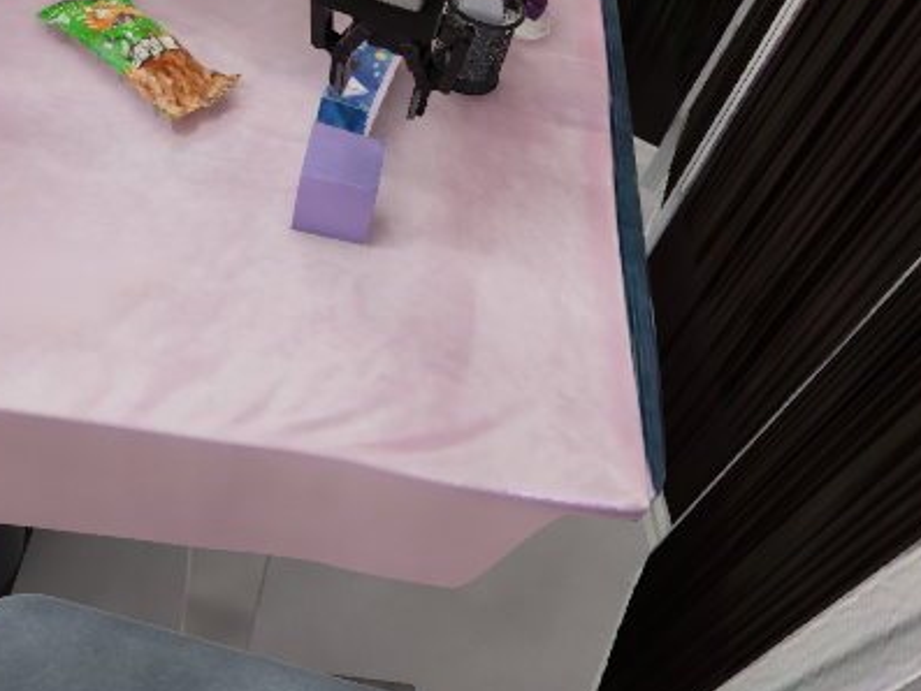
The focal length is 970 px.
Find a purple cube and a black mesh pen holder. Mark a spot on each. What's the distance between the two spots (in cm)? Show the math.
Purple cube: at (344, 207), depth ≈ 88.0 cm
Black mesh pen holder: at (467, 86), depth ≈ 109.7 cm
Difference across the image ≈ 20.4 cm
Depth difference = 109.7 - 88.0 = 21.7 cm
Straight-line distance = sqrt(difference across the image^2 + depth difference^2) = sqrt(20.4^2 + 21.7^2) = 29.8 cm
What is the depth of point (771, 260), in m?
1.37
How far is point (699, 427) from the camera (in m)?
1.54
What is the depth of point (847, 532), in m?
0.81
